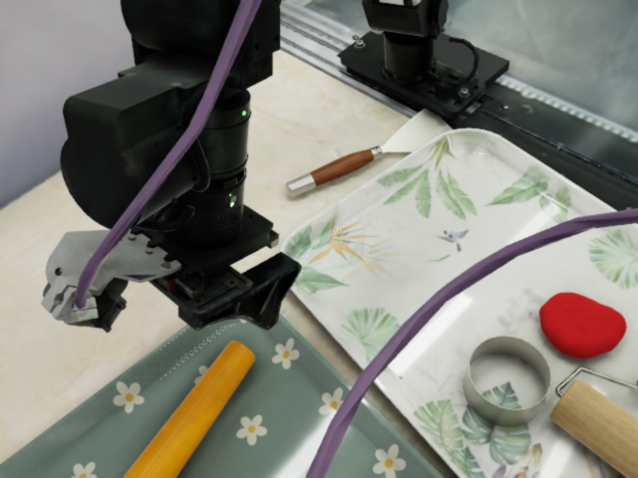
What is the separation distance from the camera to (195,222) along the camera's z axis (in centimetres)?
38.8

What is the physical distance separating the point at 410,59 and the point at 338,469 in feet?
1.596

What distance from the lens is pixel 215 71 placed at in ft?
0.940

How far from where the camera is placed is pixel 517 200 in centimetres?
63.3

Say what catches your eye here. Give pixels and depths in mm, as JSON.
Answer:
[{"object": "wooden dough roller", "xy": [603, 434], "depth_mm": 439}, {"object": "long orange stick", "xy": [180, 445], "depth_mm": 475}, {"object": "red dough", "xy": [588, 338], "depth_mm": 503}, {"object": "scraper", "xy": [405, 142], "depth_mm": 703}, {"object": "metal ring cutter", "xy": [501, 417], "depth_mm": 474}]

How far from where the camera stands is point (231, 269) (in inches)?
16.41

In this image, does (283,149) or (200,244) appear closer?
(200,244)

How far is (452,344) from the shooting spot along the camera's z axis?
53.8cm

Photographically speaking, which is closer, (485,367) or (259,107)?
(485,367)

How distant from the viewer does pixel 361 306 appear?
0.573 m

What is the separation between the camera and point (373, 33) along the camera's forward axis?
0.819 m

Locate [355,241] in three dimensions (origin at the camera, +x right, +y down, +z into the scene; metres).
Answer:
(0.039, 0.003, 0.623)

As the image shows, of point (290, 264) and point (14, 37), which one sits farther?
point (14, 37)

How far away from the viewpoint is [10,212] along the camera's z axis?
715 millimetres

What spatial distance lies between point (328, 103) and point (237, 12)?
0.495m

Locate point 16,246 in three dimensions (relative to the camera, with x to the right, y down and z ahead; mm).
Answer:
(-357, 9, 679)

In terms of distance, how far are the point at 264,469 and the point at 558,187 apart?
420mm

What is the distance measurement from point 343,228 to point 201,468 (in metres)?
0.283
